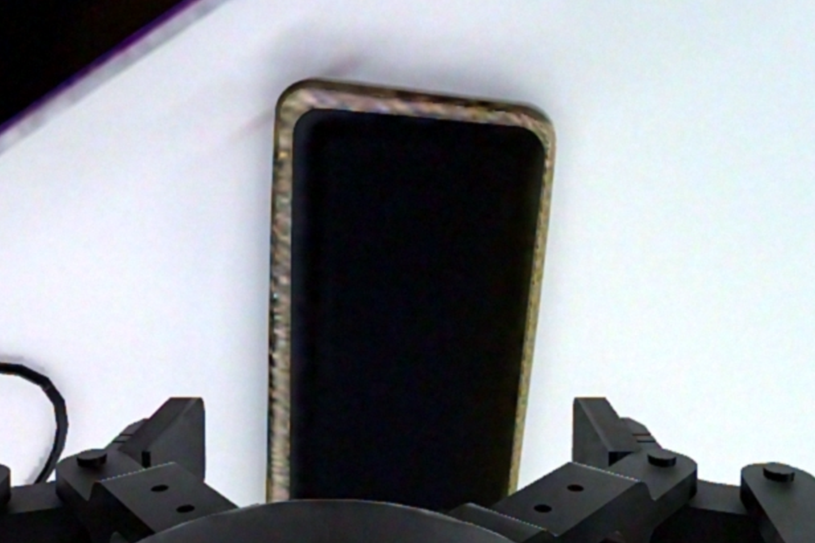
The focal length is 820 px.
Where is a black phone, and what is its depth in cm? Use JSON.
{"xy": [384, 236], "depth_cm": 21.9}
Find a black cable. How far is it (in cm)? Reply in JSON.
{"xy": [11, 368], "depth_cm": 24.3}
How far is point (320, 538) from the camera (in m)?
0.06
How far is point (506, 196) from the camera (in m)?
0.21
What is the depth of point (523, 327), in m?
0.23
